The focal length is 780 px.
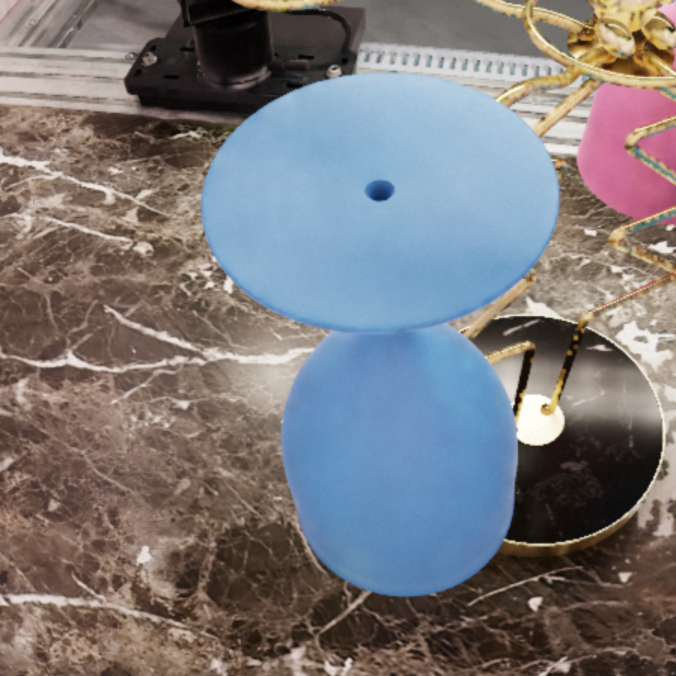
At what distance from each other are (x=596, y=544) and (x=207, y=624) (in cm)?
21.9

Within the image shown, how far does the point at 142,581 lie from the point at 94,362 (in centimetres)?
15.5

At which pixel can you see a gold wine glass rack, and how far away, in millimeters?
(563, 447), 428 millimeters

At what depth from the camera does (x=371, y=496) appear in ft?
0.717

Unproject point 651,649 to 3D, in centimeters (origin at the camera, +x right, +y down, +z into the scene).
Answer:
(15.7, 17.5, 37.6)

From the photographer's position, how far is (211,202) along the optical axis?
159mm

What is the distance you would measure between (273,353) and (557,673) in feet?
0.853

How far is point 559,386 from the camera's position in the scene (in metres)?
0.411

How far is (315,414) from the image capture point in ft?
0.722

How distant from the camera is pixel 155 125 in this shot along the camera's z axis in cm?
64.1

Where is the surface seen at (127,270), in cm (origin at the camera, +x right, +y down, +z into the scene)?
(-15.4, -4.4, 55.3)

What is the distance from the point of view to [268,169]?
0.165 metres

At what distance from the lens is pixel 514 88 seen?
0.579 feet

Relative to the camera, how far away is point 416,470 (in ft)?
0.697

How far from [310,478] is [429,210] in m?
0.104
